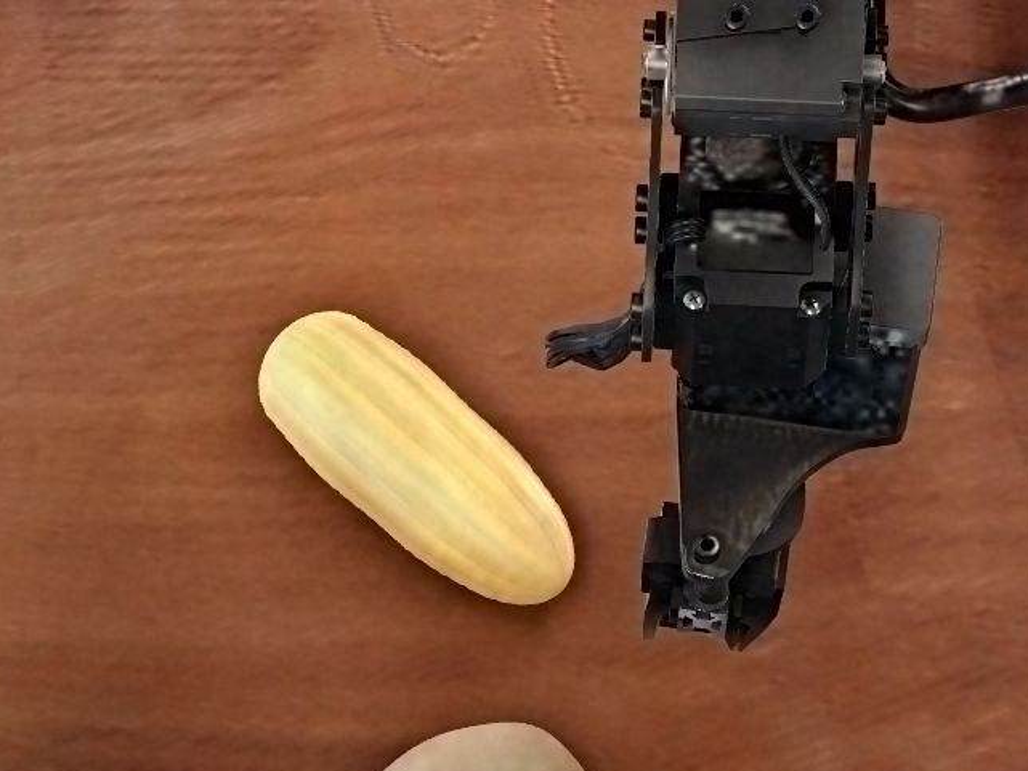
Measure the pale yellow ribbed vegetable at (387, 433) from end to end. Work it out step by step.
True size ≈ 8.7 cm
Opposite edges: (278, 336), (562, 589)
Apparent size = √((562 - 278)² + (589 - 336)²) = 380 px
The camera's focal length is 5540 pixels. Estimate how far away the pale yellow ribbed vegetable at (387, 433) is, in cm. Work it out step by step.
Distance from the camera = focal length · true size / apparent size = 5540 · 8.7 / 380 = 126.8 cm
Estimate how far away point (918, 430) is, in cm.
129.4
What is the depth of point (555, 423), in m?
1.291
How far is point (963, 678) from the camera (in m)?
1.275
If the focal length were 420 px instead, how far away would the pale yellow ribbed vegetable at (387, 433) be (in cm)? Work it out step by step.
Distance from the camera = focal length · true size / apparent size = 420 · 8.7 / 380 = 9.6 cm
